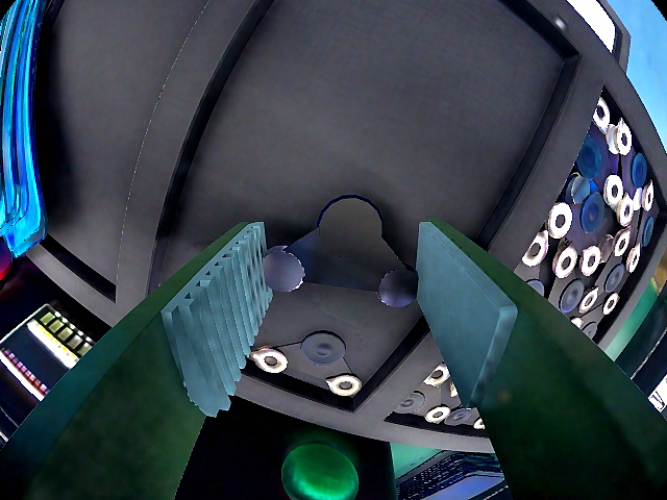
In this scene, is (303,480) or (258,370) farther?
(258,370)

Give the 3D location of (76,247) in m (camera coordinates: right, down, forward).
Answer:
(-0.121, -0.001, 0.092)

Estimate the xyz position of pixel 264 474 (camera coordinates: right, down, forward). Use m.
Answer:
(-0.029, 0.093, 0.087)

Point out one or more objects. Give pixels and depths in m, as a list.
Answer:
- blue phone cover (18, 236): 0.069 m

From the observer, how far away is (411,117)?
76 mm

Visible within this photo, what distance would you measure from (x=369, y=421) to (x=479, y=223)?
99 mm

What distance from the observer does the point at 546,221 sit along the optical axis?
0.081 m

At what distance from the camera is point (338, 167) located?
0.082 m

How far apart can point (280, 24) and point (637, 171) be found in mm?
161

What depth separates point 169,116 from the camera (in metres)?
0.067

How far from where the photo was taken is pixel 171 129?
69mm

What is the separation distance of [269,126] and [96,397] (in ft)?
0.260

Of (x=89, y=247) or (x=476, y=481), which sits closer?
(x=89, y=247)

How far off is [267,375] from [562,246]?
0.442 ft

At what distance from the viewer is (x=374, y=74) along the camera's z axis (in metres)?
0.071

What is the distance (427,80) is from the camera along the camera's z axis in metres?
0.071

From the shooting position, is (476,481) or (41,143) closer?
(41,143)

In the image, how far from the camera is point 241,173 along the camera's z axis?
0.082m
